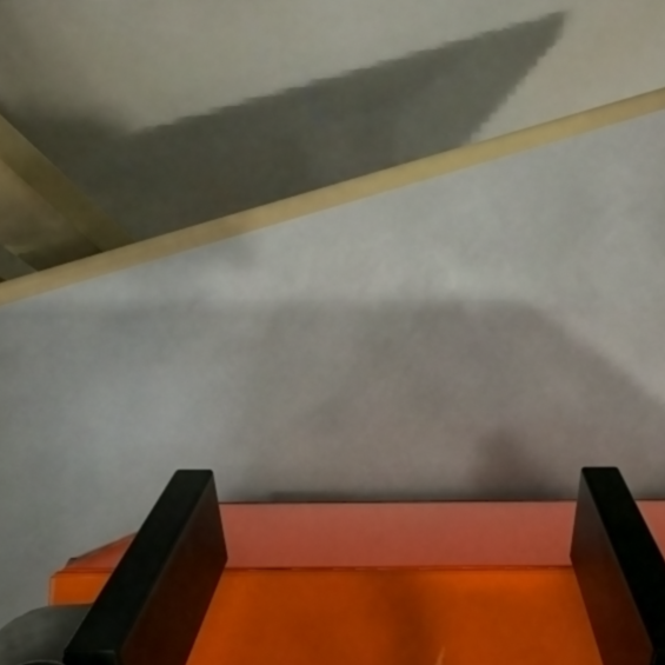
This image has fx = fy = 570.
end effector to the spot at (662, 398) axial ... 110 millimetres
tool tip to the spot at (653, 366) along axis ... 116 millimetres
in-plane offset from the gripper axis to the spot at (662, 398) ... 103 millimetres right and 39 millimetres down
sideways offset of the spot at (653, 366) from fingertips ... 101 millimetres right
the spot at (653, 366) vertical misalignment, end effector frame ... 28 millimetres down
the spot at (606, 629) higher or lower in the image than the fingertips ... lower
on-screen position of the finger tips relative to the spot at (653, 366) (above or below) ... below
